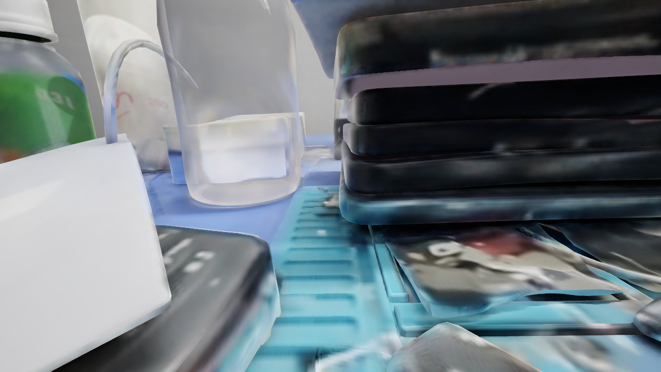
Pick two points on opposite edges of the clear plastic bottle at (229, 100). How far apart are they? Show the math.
True span ≈ 5.4 cm
Endpoints: (174, 104), (298, 97)
Apparent span = √((298 - 174)² + (104 - 97)²) = 124 px
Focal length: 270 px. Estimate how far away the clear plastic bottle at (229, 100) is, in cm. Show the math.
Depth = focal length × true span / apparent span = 270 × 5.4 / 124 = 11.8 cm
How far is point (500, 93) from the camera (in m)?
0.071
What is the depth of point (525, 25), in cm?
6.5
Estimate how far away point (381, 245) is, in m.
0.072
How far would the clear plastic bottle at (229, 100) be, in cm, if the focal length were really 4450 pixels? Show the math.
Depth = focal length × true span / apparent span = 4450 × 5.4 / 124 = 193.8 cm
